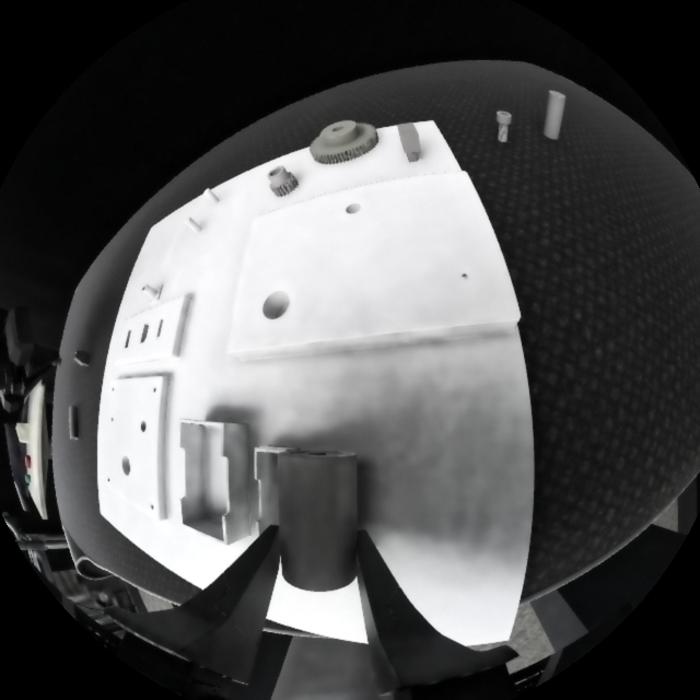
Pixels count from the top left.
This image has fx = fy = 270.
### side-to-side offset of the grey peg at (548, 129) from fingertips
(in centimeters) Return JSON. Use signs: + is right.
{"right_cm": 19.9}

### what's the forward distance to the large grey gear at (341, 139) from the fingertips along the gripper's pointing direction
(in centimeters) Return JSON.
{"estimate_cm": 13.3}

### how much do i slide the jaws over and up or down so they're lined up on the large grey gear at (341, 139)
(in centimeters) Return JSON. Use signs: + is right and down.
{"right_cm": 0.9, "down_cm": -22.9}

### Up or down, going by the wrist camera, to point the end effector at the small grey gear at (279, 189)? Return JSON.
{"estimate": "up"}

### How far is it, along the gripper's heading, from the fingertips to the small grey gear at (279, 189) in centimeters? Return JSON.
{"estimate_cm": 13.5}

### How far do the fingertips need to slide left or right to match up with the small grey gear at (279, 189) in centimeters? Return JSON. Use signs: + is right.
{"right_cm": -4.2}

### What is the remaining forward travel for the fingers to reach the grey peg at (548, 129) in centimeters? Return JSON.
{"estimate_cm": 10.4}

